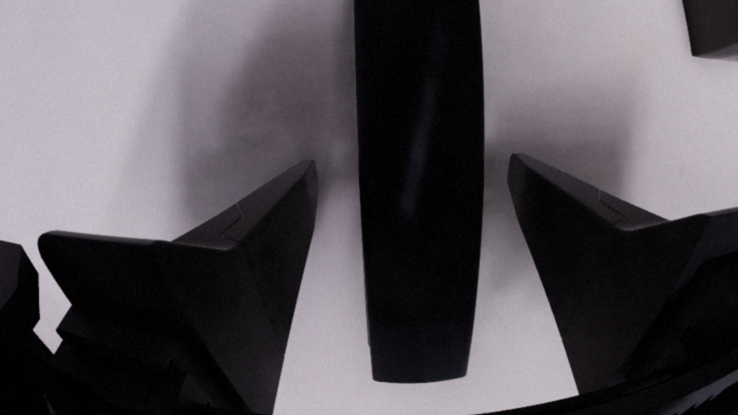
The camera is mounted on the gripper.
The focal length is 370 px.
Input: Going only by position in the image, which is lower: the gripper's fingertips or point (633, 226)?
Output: In the image, point (633, 226) appears lower than the gripper's fingertips.
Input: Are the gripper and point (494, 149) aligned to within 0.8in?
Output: no
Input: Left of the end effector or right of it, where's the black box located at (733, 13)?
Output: Pretty sure it's right.
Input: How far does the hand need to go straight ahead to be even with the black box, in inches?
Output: The black box is 0.4in ahead.
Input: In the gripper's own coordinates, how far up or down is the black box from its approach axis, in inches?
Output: Go 2.5in up.
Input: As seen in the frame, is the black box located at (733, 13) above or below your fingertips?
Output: In the frame, the black box located at (733, 13) is above the fingertips.
